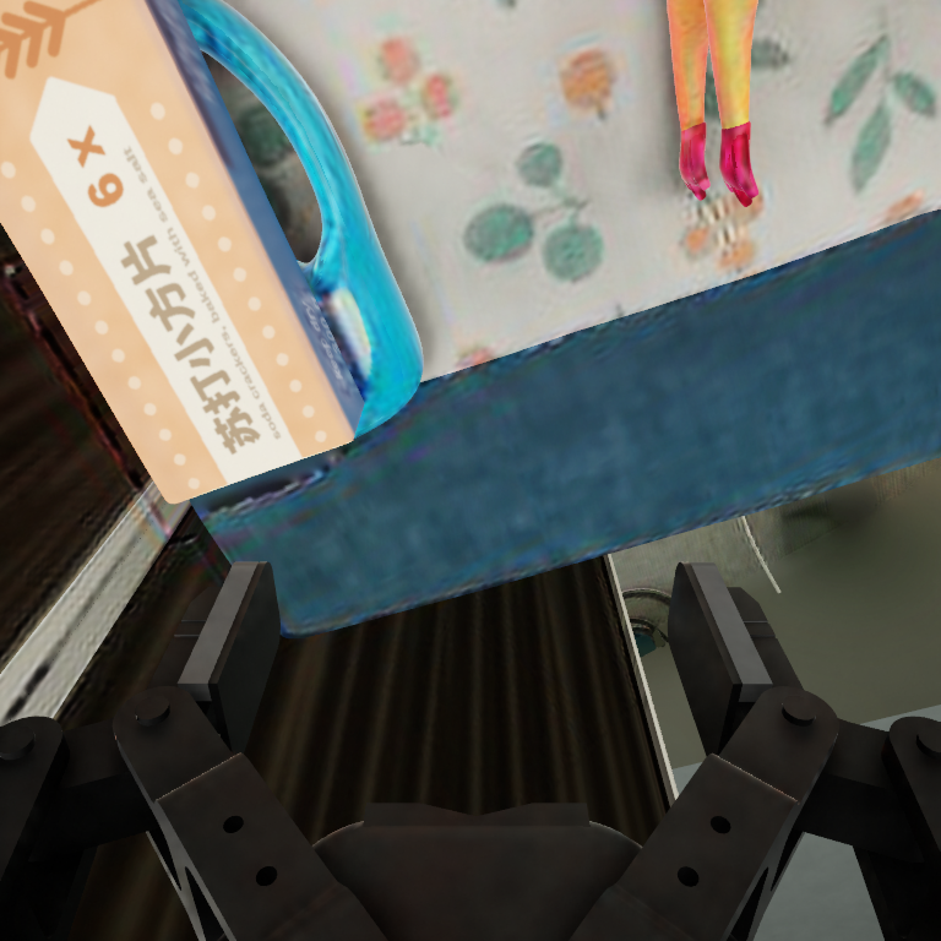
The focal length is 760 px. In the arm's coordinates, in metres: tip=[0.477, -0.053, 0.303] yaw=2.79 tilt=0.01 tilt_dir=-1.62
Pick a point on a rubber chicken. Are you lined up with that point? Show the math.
Rubber chicken: pixel (724, 39)
Where the gripper would land: (473, 277)
Gap right in the image ≈ 0.095 m
Gap up in the image ≈ 0.109 m
Image right, in the arm's axes = (cos(yaw), sin(yaw)) = (cos(2.79), sin(2.79)) = (-0.939, 0.344)
Image up, in the arm's axes = (-sin(yaw), cos(yaw)) = (-0.344, -0.939)
Move = gap right × image right + gap up × image up = 0.095 × (-0.939, 0.344) + 0.109 × (-0.344, -0.939) = (-0.127, -0.070) m
Target = tip + move = (0.477, -0.053) + (-0.127, -0.070) = (0.350, -0.123) m
Length of the move = √((-0.127)² + (-0.070)²) = 0.145 m
Lined up (within 0.02 m)? 0.145 ≥ 0.02, so no
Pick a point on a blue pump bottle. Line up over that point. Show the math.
Blue pump bottle: pixel (354, 294)
Where the gripper would land: (473, 277)
Gap right in the image ≈ -0.055 m
Gap up in the image ≈ 0.007 m (as if seen from straight overhead; perspective puts the point's pixel below the landing spot)
Image right, in the arm's axes = (cos(yaw), sin(yaw)) = (cos(2.79), sin(2.79)) = (-0.939, 0.344)
Image up, in the arm's axes = (-sin(yaw), cos(yaw)) = (-0.344, -0.939)
Move = gap right × image right + gap up × image up = -0.055 × (-0.939, 0.344) + 0.007 × (-0.344, -0.939) = (0.049, -0.025) m
Target = tip + move = (0.477, -0.053) + (0.049, -0.025) = (0.526, -0.078) m
Length of the move = √(0.049² + (-0.025)²) = 0.055 m
Lined up before moving (within 0.02 m)? 0.055 ≥ 0.02, so no
